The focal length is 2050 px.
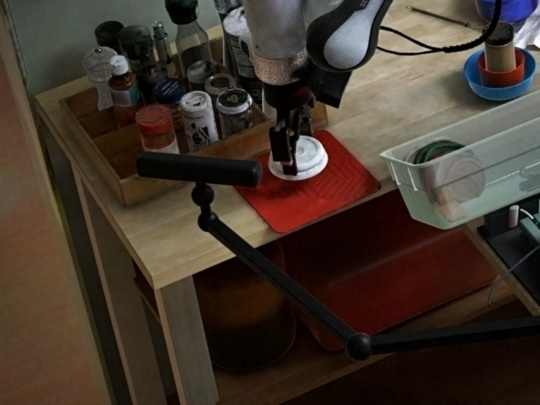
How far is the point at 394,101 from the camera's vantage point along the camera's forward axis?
3.314 meters

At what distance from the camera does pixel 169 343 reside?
3.321 metres

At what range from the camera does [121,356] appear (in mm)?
3823

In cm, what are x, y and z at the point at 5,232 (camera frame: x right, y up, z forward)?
(-59.7, -6.7, 462.4)

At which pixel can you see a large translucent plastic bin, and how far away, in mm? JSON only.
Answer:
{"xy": [467, 188], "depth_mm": 3031}

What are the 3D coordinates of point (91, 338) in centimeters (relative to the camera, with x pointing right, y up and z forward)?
(-33.7, -25.6, 385.7)

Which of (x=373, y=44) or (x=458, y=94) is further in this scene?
(x=458, y=94)

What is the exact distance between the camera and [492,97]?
128.20 inches

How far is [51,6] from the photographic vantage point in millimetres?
3384

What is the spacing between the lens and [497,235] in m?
3.096

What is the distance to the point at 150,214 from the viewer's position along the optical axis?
10.439 feet

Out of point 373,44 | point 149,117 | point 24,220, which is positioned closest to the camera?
point 373,44

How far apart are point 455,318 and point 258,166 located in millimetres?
884

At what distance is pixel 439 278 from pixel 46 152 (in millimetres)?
710

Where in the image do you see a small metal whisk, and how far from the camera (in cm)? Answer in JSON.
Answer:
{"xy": [429, 13], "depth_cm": 347.9}

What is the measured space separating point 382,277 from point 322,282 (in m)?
0.103

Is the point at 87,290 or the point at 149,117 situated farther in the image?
the point at 87,290

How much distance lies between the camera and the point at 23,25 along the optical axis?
3381mm

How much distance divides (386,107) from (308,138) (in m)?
0.194
